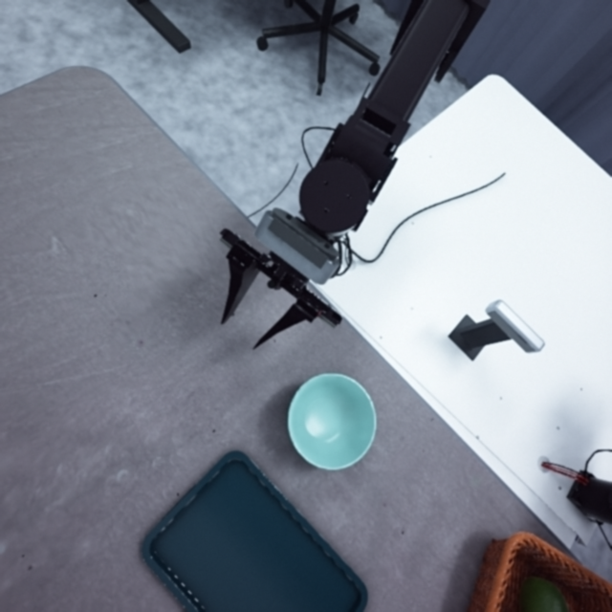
est. distance the spot at [23, 315] to the teal green bowl at pixel [343, 424] ... 47.1 centimeters
sensor-to-teal green bowl at pixel [343, 424] distance ... 48.8 centimeters
the spot at [404, 371] distance from lens ... 54.3 centimeters
viewer distance to the spot at [23, 315] ... 45.4 centimeters
deeper object, the spot at [143, 304] vs the spot at [561, 170] ... the spot at [561, 170]
the spot at [210, 154] observed depth ... 145.2 centimeters
